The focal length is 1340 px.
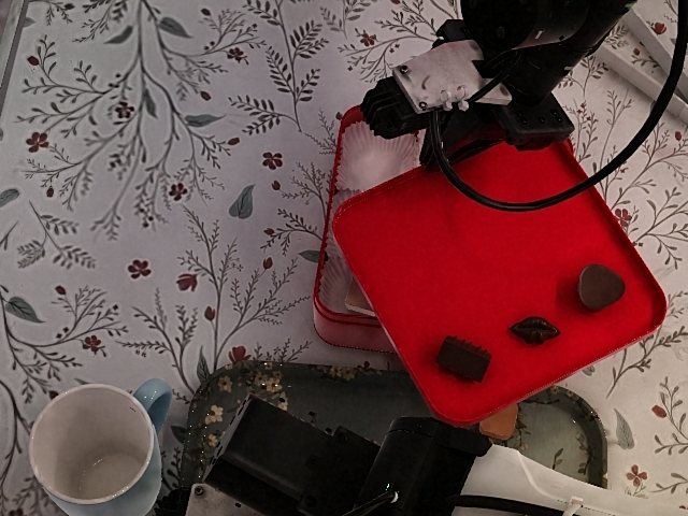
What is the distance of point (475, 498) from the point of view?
0.64m

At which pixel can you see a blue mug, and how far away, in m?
[111, 463], 0.981 m

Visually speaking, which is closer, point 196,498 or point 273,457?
point 273,457

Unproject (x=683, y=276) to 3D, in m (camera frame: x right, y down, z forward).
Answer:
(0.268, 0.015, 1.057)

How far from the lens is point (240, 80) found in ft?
3.71

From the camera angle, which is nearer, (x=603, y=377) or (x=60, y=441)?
(x=60, y=441)

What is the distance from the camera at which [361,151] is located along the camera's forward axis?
1095 mm

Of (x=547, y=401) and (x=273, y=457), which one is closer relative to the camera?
(x=273, y=457)

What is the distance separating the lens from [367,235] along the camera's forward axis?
0.96 meters

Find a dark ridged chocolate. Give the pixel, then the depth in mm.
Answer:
[450, 354], 906 mm

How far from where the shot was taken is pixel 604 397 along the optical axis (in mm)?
1014

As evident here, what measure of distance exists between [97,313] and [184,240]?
9.0 centimetres

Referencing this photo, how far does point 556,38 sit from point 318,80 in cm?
34.6

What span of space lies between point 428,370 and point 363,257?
0.10 metres

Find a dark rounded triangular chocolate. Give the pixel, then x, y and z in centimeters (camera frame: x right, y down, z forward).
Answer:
(592, 294), at (17.2, 2.5, 92.6)

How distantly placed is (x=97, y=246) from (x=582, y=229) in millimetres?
381

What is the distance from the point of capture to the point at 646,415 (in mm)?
1009

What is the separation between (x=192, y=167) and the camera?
1.09 m

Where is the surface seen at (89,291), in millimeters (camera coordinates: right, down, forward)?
(-199, 26, 1046)

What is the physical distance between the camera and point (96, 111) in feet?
3.66
